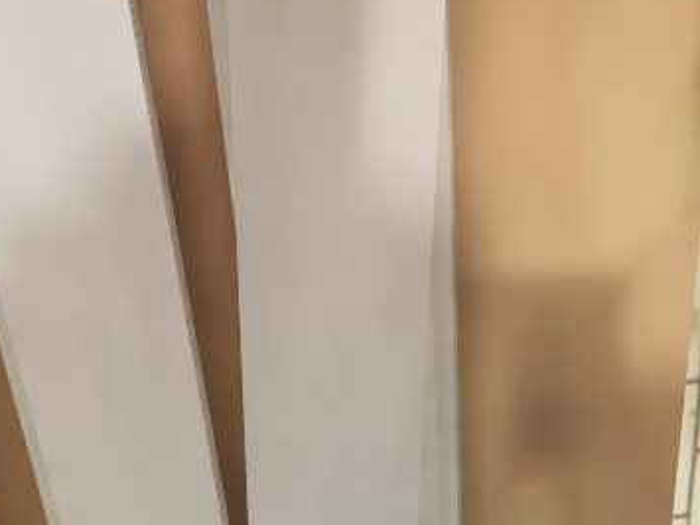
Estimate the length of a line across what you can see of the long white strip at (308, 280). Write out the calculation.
Real size ≈ 2.7 cm
Edge pixels: (239, 280), (429, 280)
Size in pixels = 429 − 239 = 190 px
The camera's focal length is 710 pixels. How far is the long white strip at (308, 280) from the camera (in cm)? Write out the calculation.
Depth = focal length × real size / size in pixels = 710 × 2.7 / 190 = 10.1 cm
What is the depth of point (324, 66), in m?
0.09
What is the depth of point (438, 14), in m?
0.09
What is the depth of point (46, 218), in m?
0.10
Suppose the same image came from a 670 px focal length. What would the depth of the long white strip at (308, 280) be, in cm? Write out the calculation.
Depth = focal length × real size / size in pixels = 670 × 2.7 / 190 = 9.5 cm
